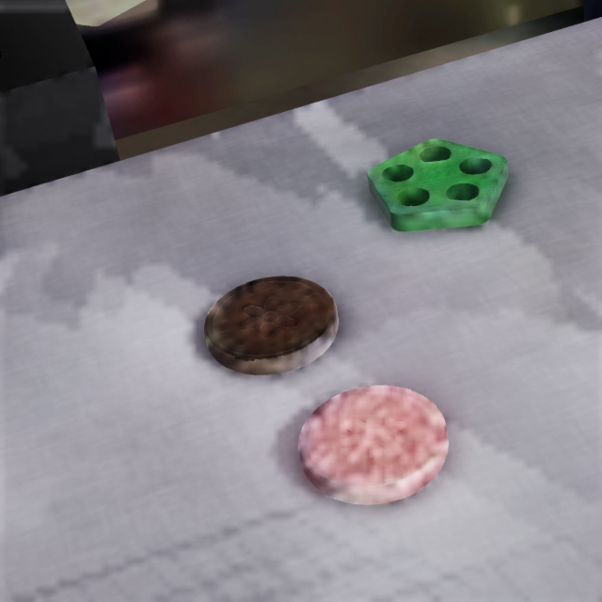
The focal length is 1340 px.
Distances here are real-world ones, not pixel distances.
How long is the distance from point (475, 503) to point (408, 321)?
88 millimetres

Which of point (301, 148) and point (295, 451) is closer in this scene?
point (295, 451)

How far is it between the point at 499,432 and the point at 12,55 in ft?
1.215

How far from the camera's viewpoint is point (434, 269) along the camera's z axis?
18.87 inches

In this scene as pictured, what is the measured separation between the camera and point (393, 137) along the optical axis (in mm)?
554

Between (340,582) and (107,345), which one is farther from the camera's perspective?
(107,345)

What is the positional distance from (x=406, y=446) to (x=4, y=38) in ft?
1.267

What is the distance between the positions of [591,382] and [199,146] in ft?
0.723

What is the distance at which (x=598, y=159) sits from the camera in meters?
0.520

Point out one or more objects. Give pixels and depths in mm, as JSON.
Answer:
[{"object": "green pentagon block", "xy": [435, 185], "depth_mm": 506}, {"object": "pink round disc", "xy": [363, 467], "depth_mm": 395}]

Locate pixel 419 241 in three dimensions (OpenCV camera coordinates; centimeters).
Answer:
(4.3, -2.2, 49.4)

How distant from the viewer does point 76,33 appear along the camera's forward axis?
26.83 inches

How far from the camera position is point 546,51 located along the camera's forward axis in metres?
0.593

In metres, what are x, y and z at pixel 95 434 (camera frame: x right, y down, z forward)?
(-0.067, 0.043, 0.436)

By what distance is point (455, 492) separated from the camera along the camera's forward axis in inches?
15.48

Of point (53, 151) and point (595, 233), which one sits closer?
point (595, 233)

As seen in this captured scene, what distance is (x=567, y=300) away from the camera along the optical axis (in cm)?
45.5

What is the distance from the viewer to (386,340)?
1.484ft
